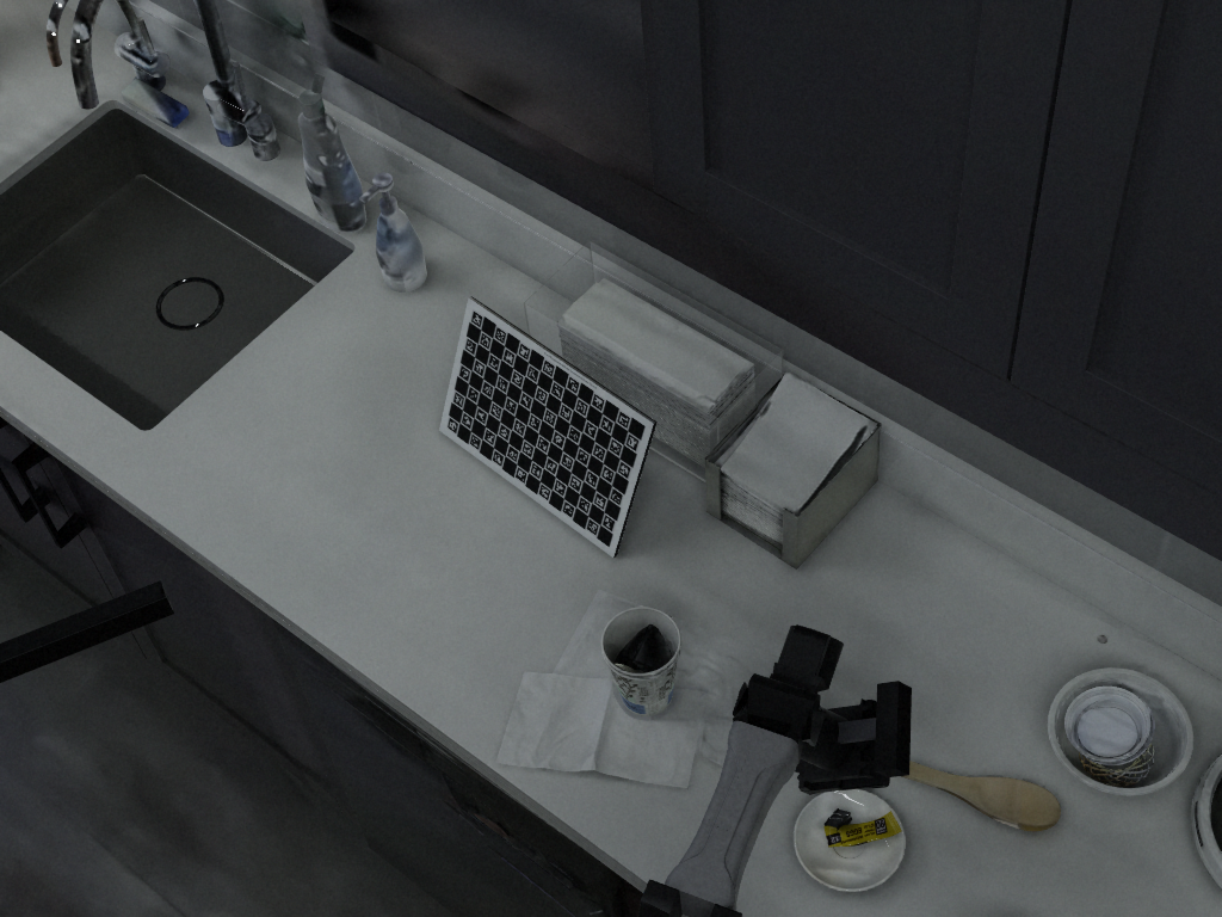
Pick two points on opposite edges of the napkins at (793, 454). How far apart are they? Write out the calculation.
Actual span ≈ 15.8 cm
Edge pixels: (762, 501), (832, 397)
Span in pixels = sqrt((832 - 762)^2 + (501 - 397)^2) = 125 px
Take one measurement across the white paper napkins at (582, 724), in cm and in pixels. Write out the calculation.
Actual span ≈ 21.8 cm
Edge pixels: (510, 715), (696, 739)
Span in pixels = sqrt((696 - 510)^2 + (739 - 715)^2) = 188 px
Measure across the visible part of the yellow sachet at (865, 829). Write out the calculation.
Actual span ≈ 7.9 cm
Edge pixels: (827, 839), (897, 822)
Span in pixels = sqrt((897 - 827)^2 + (839 - 822)^2) = 72 px
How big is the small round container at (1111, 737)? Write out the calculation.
Actual span ≈ 9.1 cm
Edge pixels: (1064, 724), (1150, 724)
Span in pixels = 1150 - 1064 = 86 px
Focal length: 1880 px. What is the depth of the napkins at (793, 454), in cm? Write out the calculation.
Distance from the camera = focal length * actual span / span in pixels = 1880 * 15.8 / 125 = 237.6 cm
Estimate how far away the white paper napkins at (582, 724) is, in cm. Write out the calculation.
Distance from the camera = focal length * actual span / span in pixels = 1880 * 21.8 / 188 = 218.0 cm
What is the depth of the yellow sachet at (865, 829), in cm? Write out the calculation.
Distance from the camera = focal length * actual span / span in pixels = 1880 * 7.9 / 72 = 206.3 cm
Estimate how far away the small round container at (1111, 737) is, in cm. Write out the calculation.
Distance from the camera = focal length * actual span / span in pixels = 1880 * 9.1 / 86 = 198.9 cm
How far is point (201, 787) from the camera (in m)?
3.108
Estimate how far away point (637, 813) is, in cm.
209.8
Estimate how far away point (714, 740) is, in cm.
214.4
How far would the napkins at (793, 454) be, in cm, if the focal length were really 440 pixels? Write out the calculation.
Distance from the camera = focal length * actual span / span in pixels = 440 * 15.8 / 125 = 55.6 cm
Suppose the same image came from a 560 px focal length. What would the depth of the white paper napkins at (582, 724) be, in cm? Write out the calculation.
Distance from the camera = focal length * actual span / span in pixels = 560 * 21.8 / 188 = 64.9 cm
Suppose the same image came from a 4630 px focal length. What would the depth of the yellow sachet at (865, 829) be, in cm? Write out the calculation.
Distance from the camera = focal length * actual span / span in pixels = 4630 * 7.9 / 72 = 508.0 cm
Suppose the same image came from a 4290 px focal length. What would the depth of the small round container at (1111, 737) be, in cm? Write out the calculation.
Distance from the camera = focal length * actual span / span in pixels = 4290 * 9.1 / 86 = 453.9 cm
